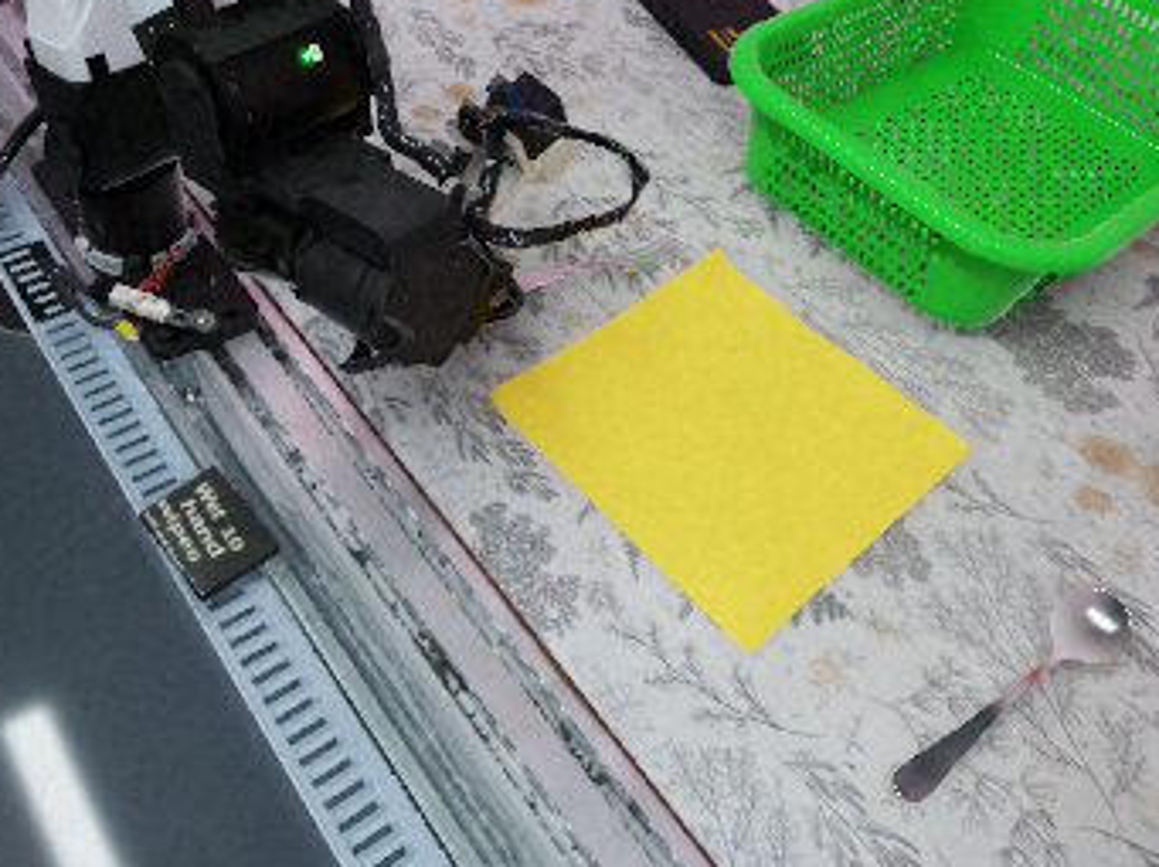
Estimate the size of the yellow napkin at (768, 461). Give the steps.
Actual span ~ 19.8 cm
Edge pixels: (620, 313), (859, 552)
Span in the image = sqrt((859 - 620)**2 + (552 - 313)**2) = 338 px
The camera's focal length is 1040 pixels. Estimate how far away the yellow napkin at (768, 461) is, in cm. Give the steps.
Depth = focal length * actual span / span in the image = 1040 * 19.8 / 338 = 60.9 cm
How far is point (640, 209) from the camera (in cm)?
72.5
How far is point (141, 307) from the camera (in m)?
0.591
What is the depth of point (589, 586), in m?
0.528
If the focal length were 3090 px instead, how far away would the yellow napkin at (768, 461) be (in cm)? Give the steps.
Depth = focal length * actual span / span in the image = 3090 * 19.8 / 338 = 181.0 cm
